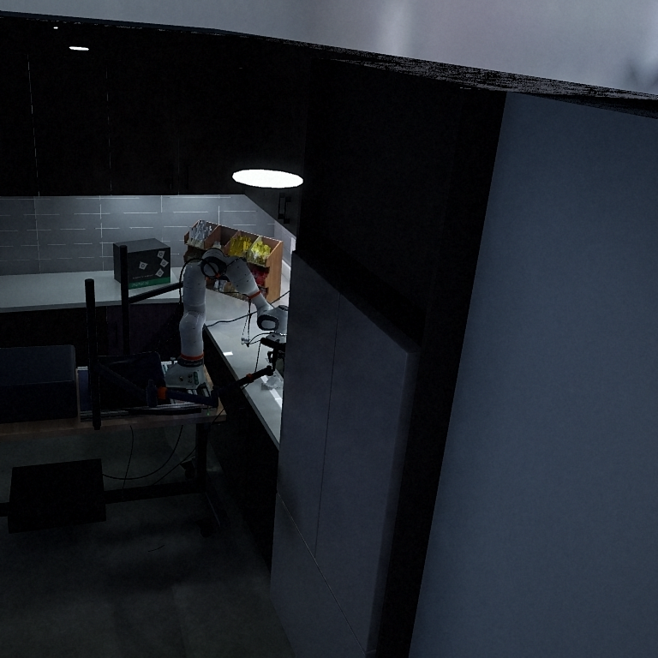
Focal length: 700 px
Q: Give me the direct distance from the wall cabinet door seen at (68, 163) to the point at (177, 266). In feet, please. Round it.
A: 4 ft
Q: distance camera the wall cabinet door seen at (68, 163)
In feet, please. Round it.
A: 14 ft
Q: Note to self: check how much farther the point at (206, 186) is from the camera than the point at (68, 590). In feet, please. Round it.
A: 4 ft
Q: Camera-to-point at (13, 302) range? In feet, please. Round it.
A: 14 ft
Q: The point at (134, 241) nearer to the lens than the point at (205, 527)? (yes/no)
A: no
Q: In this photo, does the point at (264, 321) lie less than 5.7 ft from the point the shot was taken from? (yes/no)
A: no
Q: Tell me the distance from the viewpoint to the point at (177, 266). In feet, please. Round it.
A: 17 ft
